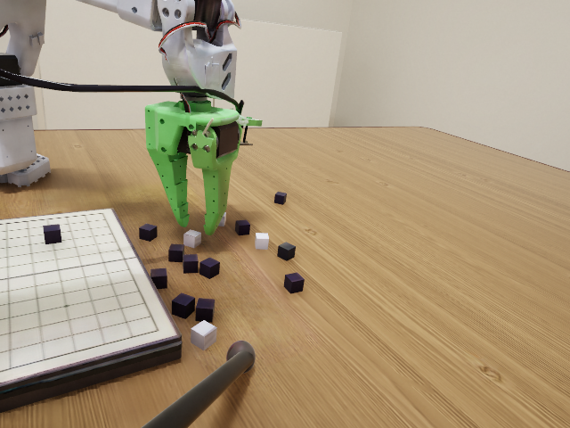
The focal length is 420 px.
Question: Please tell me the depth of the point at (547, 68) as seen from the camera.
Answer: That's 136.1cm.

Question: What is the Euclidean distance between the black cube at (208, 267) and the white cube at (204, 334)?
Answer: It's about 7.6cm.

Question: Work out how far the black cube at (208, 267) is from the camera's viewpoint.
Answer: Depth: 31.4cm.

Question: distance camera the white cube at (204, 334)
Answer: Its depth is about 24.5cm.

